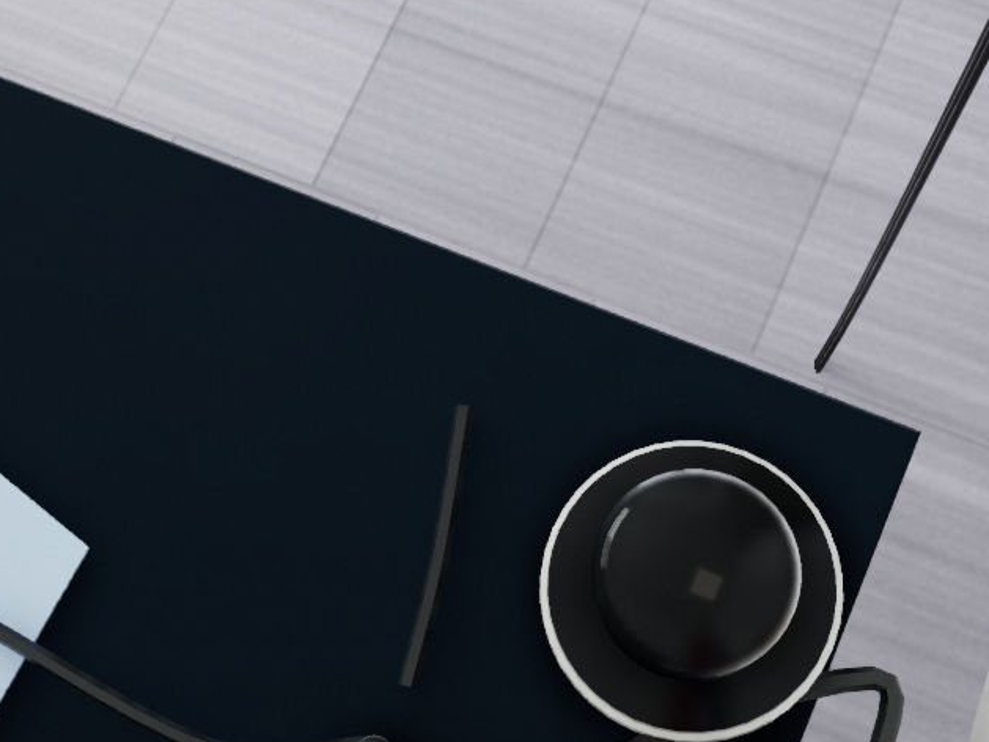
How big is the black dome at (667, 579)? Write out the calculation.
Physical size ≈ 5.0 cm
Edges: (555, 523), (826, 659)
Size in pixels = √((826 − 555)² + (659 − 523)²) = 303 px
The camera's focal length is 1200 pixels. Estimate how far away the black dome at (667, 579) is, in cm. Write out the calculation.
Depth = focal length × physical size ÷ size in pixels = 1200 × 5.0 ÷ 303 = 19.8 cm
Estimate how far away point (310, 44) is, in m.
1.06
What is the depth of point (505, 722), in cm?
20.8
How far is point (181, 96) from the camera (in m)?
1.06
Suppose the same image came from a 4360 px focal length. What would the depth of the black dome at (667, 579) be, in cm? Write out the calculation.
Depth = focal length × physical size ÷ size in pixels = 4360 × 5.0 ÷ 303 = 71.9 cm
